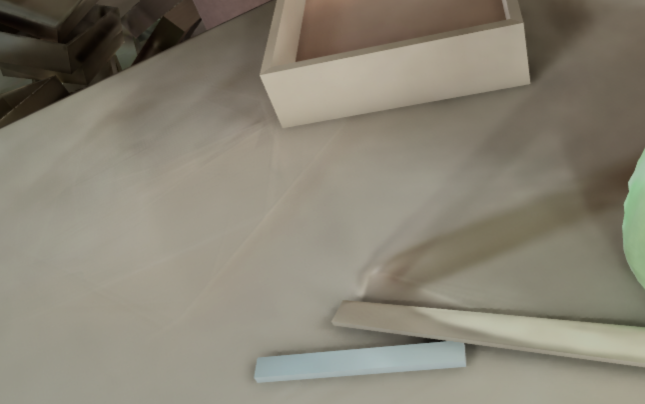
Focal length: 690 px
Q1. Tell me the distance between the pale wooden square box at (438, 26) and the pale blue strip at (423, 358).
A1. 31.1 centimeters

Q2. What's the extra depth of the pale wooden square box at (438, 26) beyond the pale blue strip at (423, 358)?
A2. It's 19.7 centimeters deeper.

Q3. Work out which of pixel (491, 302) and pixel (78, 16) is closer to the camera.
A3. That would be pixel (491, 302).

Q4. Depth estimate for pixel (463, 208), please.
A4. Its depth is about 46.0 centimeters.

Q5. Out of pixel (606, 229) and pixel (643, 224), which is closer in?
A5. Closer: pixel (643, 224)

